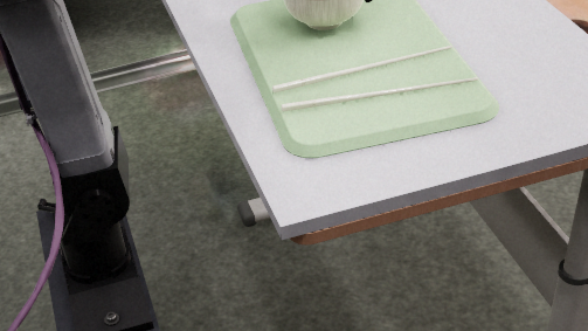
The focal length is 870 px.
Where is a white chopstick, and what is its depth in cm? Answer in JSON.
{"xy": [296, 83], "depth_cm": 110.1}
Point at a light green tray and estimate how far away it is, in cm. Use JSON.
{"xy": [399, 32], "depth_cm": 118.0}
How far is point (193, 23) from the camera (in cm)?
128.5
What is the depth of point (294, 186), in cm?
98.2
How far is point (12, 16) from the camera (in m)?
0.690
